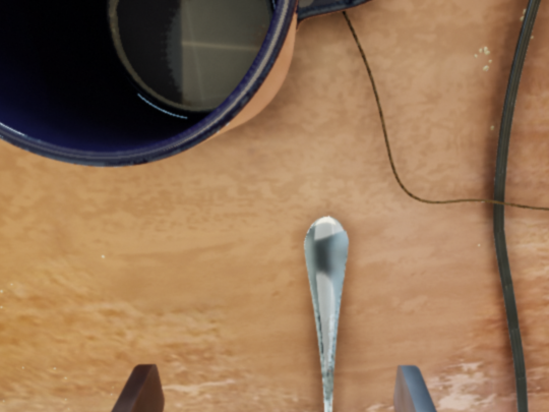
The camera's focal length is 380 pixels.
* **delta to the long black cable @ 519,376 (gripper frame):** Right by 129 mm, down by 60 mm and forward by 48 mm
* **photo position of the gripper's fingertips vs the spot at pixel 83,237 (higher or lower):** Lower
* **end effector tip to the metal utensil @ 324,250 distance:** 64 mm
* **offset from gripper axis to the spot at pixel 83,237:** Left by 100 mm and up by 21 mm
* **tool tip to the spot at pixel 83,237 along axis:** 61 mm
